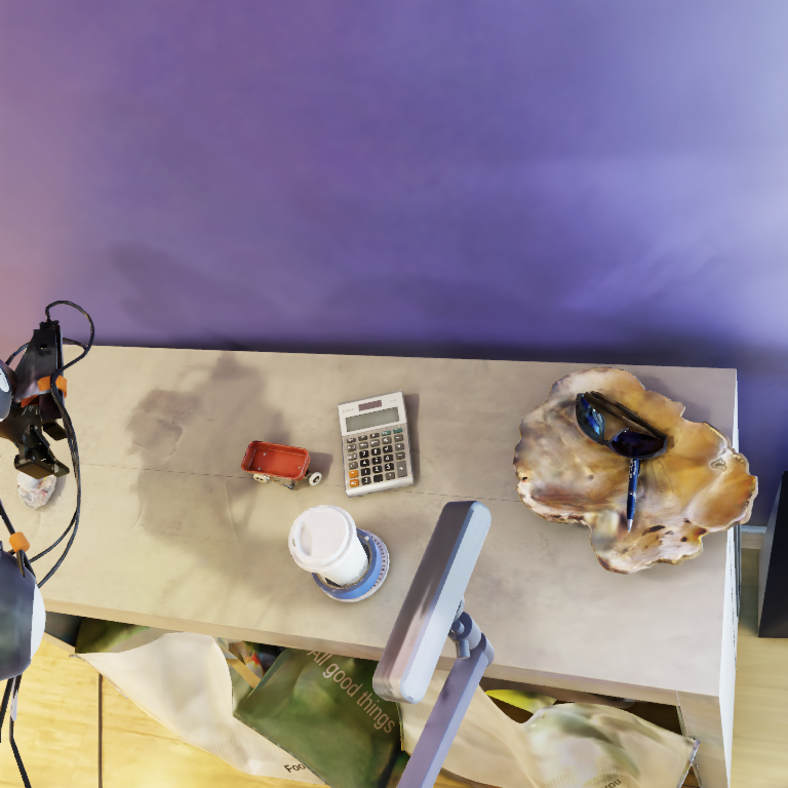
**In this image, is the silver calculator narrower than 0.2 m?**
yes

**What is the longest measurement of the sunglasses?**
~0.13 m

